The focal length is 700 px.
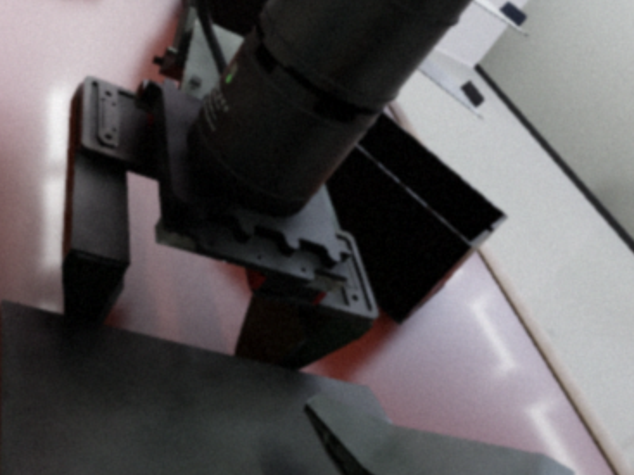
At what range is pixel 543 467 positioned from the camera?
8.43 inches

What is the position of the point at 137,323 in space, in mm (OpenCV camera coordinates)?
(-89, 42, 335)

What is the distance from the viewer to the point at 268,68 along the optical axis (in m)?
0.240

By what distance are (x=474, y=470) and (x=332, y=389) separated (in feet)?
0.358

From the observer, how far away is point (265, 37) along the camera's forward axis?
0.237 metres

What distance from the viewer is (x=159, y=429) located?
222 millimetres

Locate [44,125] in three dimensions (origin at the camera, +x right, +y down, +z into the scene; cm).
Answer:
(-16.7, -6.9, 41.1)

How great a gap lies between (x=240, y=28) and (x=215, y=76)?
38.6 centimetres

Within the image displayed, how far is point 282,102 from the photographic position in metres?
0.238

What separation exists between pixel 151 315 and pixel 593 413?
346mm

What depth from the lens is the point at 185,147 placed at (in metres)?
0.268

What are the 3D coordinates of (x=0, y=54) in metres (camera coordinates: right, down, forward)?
(-0.209, -0.121, 0.441)

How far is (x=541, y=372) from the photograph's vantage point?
539 mm

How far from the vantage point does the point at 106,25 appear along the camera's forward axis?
22.14 inches

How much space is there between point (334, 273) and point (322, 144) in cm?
5.6

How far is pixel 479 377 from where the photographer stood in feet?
1.584
